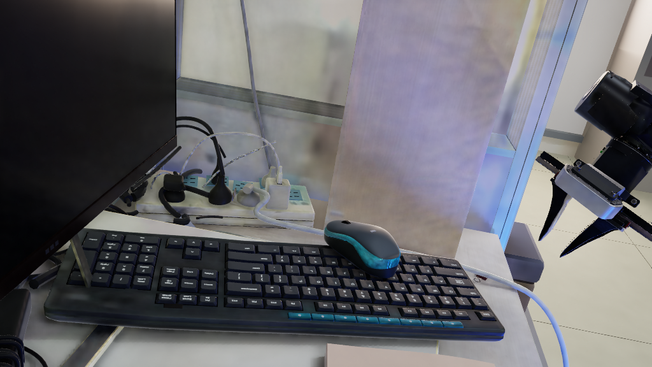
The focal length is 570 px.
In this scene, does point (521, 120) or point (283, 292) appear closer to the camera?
point (283, 292)

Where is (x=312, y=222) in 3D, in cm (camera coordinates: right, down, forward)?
(-2.1, 5.9, 87.0)

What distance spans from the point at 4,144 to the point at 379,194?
524mm

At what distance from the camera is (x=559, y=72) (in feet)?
2.790

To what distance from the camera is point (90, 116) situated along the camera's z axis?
507 millimetres

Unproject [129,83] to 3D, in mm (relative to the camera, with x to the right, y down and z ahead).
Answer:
(-198, -100, 571)

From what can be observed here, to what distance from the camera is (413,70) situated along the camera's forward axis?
0.747m

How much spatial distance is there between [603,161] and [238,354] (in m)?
0.494

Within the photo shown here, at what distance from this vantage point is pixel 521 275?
1.305 metres

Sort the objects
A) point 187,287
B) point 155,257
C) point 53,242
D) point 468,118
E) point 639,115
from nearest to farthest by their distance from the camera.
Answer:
point 53,242, point 187,287, point 155,257, point 639,115, point 468,118

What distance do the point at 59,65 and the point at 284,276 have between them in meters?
0.297

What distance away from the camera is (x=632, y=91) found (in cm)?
67.6

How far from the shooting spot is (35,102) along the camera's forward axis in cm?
42.5

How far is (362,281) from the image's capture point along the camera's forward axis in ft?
2.036

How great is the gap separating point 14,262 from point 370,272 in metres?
0.349

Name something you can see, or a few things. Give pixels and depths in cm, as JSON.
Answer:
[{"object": "black keyboard", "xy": [226, 292], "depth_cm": 56.1}]

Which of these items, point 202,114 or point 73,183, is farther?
point 202,114

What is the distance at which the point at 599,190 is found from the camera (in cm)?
62.8
